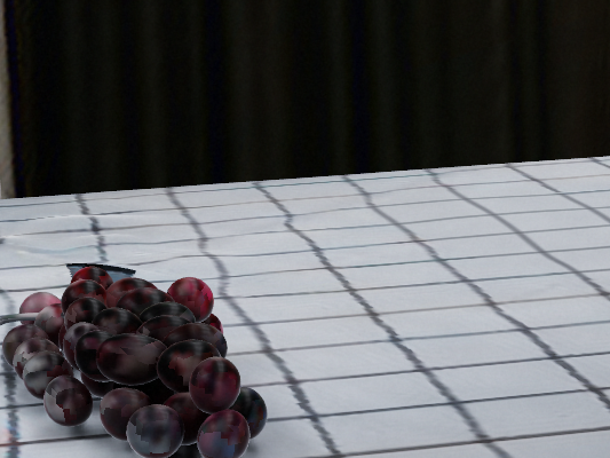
Say the depth of the spot at (25, 431).
581 millimetres
closer to camera: the dark red grapes at (165, 365) or the spot at (349, 163)?
The dark red grapes at (165, 365)
Where along the depth axis is the spot at (461, 350), counting from the camera?
652 millimetres
What's the z-distance of the spot at (600, 180) from the camera?
950 millimetres
From the camera, how far is the spot at (271, 102)?
1309 millimetres
